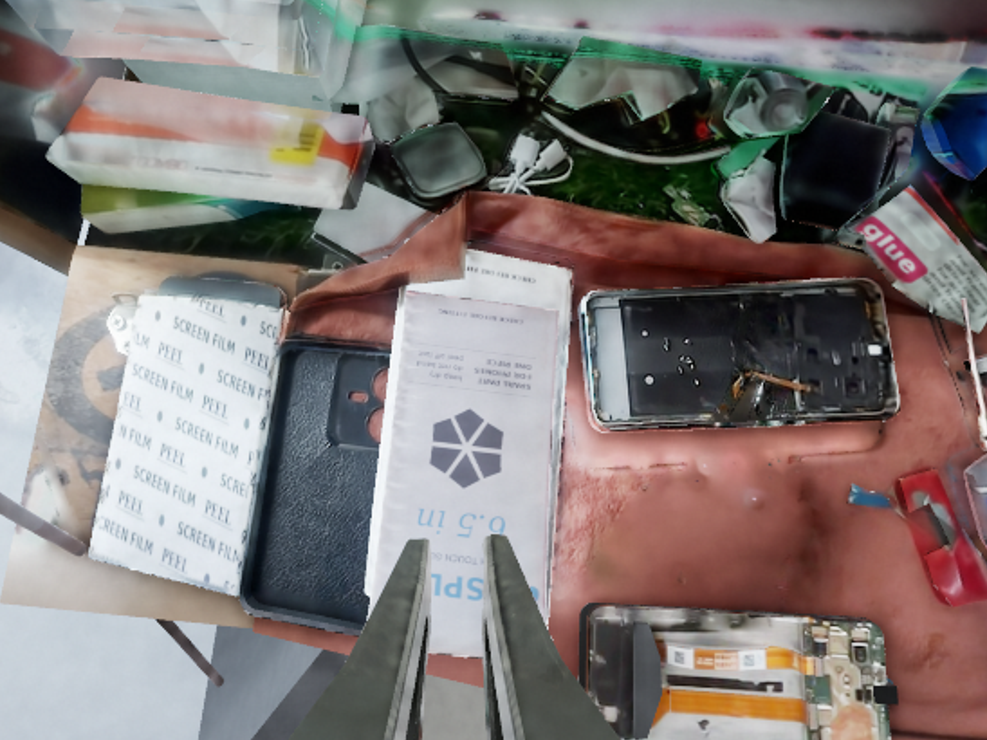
Tell me the gap between the fingertips and the opened smartphone.
About 0.237 metres.
Which is nearer to the fingertips of the gripper, pixel column 652, row 648 or pixel column 735, row 363?
Pixel column 652, row 648.
